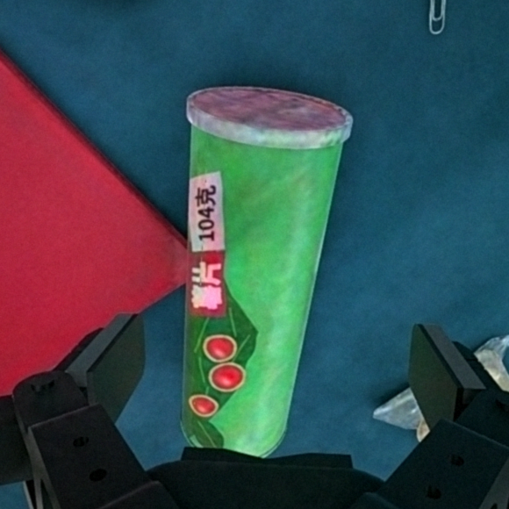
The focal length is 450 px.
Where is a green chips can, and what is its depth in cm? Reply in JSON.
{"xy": [249, 269], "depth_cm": 19.4}
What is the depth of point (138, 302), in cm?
26.5
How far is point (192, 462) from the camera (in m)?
0.079
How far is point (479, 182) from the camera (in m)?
0.265
